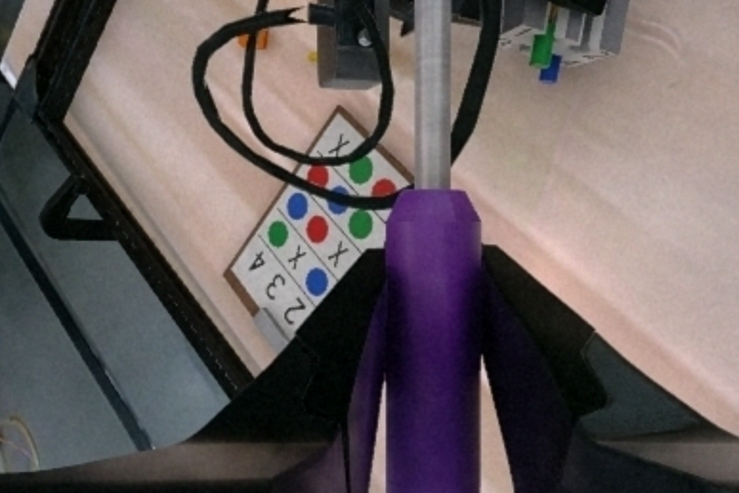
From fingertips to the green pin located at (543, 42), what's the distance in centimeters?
18.2
